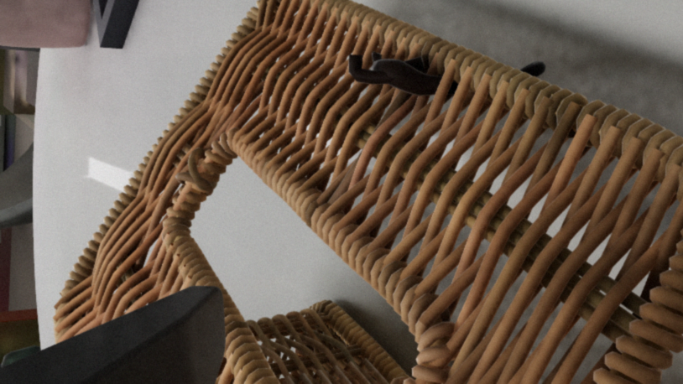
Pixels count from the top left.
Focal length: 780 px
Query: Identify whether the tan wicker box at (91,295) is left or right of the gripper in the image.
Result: left
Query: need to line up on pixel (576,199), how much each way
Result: right 1.3 centimeters, then up 1.0 centimeters
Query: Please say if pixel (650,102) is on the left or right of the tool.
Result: right
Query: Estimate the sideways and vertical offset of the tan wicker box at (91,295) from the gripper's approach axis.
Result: left 11.6 centimeters, then down 5.1 centimeters
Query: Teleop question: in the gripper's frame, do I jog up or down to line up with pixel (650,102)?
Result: up
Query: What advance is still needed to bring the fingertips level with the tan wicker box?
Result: about 10.8 centimeters
